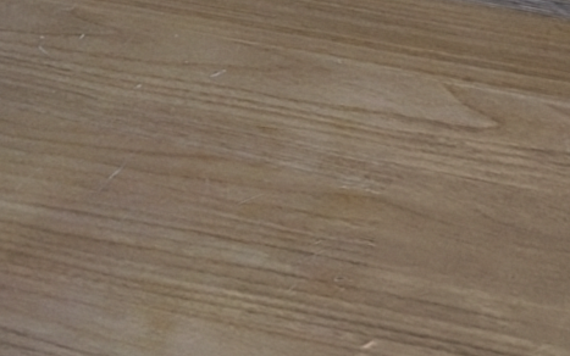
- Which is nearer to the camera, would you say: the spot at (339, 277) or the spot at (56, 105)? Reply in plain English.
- The spot at (339, 277), I think.
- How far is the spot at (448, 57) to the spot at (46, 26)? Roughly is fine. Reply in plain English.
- Looks like 23 cm.
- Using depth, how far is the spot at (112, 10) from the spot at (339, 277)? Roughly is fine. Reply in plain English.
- Somewhere around 22 cm.
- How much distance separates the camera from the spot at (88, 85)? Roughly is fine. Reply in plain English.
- The camera is 49 cm from the spot at (88, 85).
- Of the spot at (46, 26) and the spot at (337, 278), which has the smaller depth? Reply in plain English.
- Looks like the spot at (337, 278).
